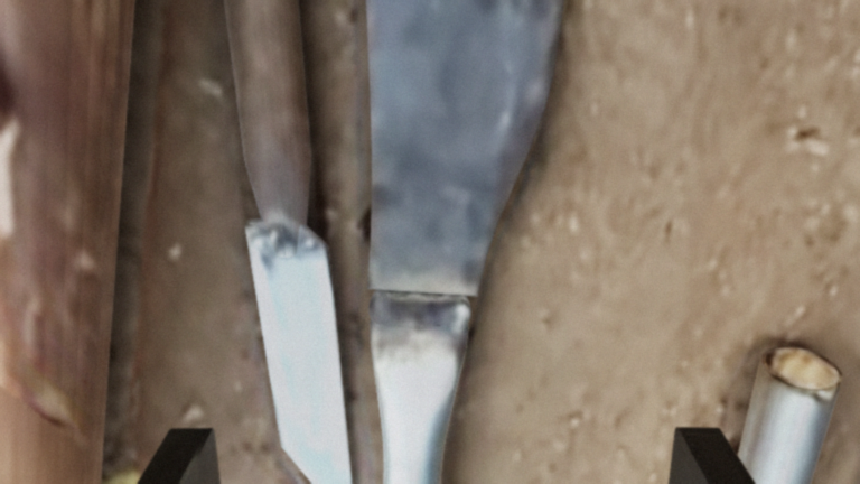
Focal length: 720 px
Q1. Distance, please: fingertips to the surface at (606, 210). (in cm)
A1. Distance from the claw tips to the surface at (606, 210) is estimated at 17.1 cm.

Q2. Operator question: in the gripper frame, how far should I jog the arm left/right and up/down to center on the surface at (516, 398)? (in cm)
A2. Aligning the claw with the surface at (516, 398) in gripper coordinates takes 3.8 cm right and 9.5 cm down.

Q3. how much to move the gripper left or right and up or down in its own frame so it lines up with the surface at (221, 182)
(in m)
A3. To line the gripper up with the surface at (221, 182) in its own frame, it should move 0.086 m left and 0.015 m up.

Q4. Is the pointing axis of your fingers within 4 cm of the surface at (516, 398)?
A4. No.

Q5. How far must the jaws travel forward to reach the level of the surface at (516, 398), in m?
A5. The remaining forward travel before the fingers are even with the surface at (516, 398) is 0.168 m.

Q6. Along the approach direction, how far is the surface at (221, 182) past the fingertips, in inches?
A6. The forward offset of the surface at (221, 182) from the gripper's fingertips along the approach axis is 5.9 in.

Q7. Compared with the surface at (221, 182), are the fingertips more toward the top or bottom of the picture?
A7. The fingertips are nearer the bottom of the picture than the surface at (221, 182).

